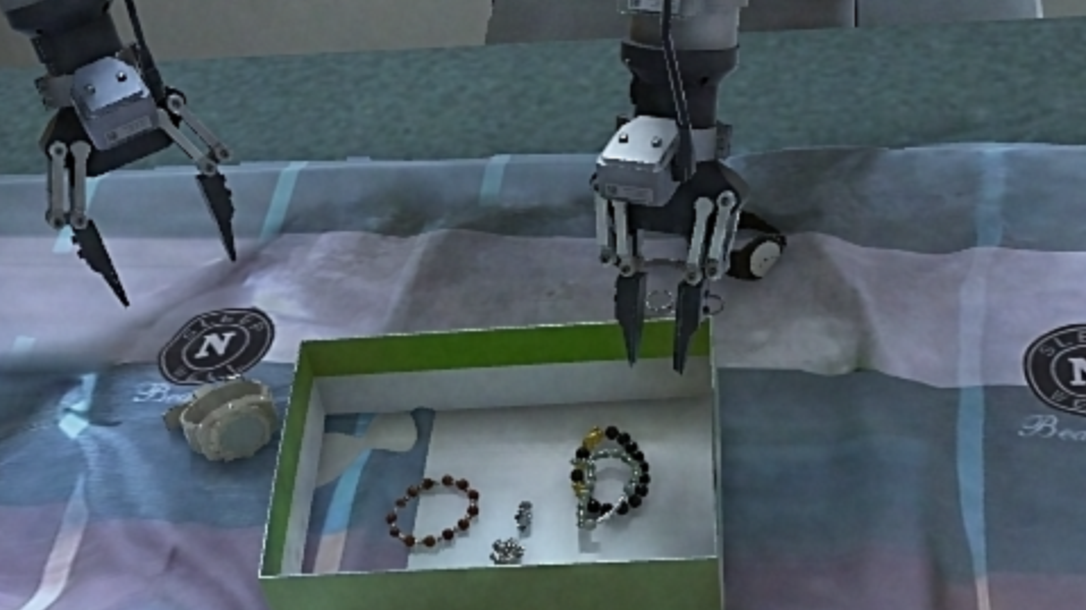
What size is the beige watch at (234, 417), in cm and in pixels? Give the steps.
Physical size ≈ 6.2 cm
Endpoints: (186, 433), (275, 405)
Size in pixels = √((275 − 186)² + (433 − 405)²) = 93 px
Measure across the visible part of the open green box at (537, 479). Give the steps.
Physical size ≈ 28.5 cm
Endpoints: (272, 487), (720, 475)
Size in pixels = √((720 − 272)² + (487 − 475)²) = 448 px
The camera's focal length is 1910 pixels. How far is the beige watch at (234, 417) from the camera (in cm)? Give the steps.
Depth = focal length × physical size / size in pixels = 1910 × 6.2 / 93 = 127.3 cm
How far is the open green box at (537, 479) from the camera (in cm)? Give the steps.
Depth = focal length × physical size / size in pixels = 1910 × 28.5 / 448 = 121.5 cm
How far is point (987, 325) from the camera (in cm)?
128.4
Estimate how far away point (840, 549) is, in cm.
117.3
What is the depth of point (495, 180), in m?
1.443
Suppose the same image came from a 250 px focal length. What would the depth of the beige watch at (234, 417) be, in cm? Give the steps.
Depth = focal length × physical size / size in pixels = 250 × 6.2 / 93 = 16.7 cm
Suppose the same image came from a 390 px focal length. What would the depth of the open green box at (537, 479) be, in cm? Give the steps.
Depth = focal length × physical size / size in pixels = 390 × 28.5 / 448 = 24.8 cm
